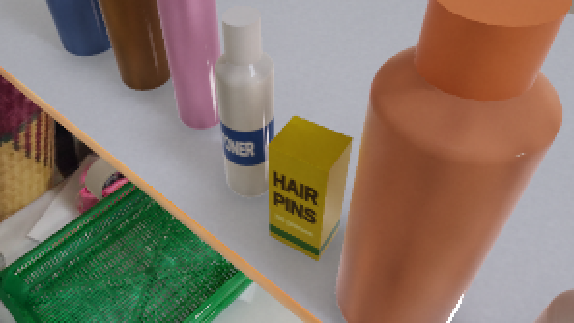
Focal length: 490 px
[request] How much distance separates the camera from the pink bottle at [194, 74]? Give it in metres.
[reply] 0.277 m.
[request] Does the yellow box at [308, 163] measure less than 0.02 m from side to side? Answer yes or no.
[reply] No.
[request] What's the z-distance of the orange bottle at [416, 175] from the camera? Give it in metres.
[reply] 0.132 m.
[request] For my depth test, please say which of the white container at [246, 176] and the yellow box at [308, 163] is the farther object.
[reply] The white container.
